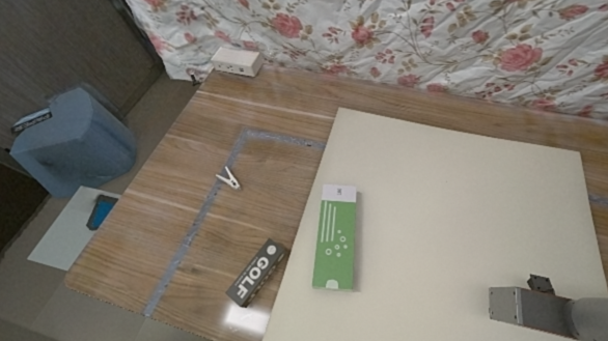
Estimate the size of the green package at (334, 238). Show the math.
Actual size: about 20.6 cm
Opposite edges: (332, 290), (337, 184)
Apparent size = sqrt((337 - 332)^2 + (290 - 184)^2) = 106 px
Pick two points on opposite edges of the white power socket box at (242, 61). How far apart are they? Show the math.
Actual size: about 15.2 cm
Opposite edges: (212, 57), (261, 65)
Apparent size = sqrt((261 - 212)^2 + (65 - 57)^2) = 50 px
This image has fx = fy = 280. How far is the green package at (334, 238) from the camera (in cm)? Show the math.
Depth = focal length * actual size / apparent size = 280 * 20.6 / 106 = 54.4 cm
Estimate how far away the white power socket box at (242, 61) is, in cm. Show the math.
Depth = focal length * actual size / apparent size = 280 * 15.2 / 50 = 85.1 cm
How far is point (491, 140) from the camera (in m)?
0.720
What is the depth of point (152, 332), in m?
1.267
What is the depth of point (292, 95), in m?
0.844
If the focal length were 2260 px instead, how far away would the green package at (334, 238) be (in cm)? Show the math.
Depth = focal length * actual size / apparent size = 2260 * 20.6 / 106 = 439.2 cm
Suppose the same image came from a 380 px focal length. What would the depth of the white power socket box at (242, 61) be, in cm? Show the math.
Depth = focal length * actual size / apparent size = 380 * 15.2 / 50 = 115.5 cm
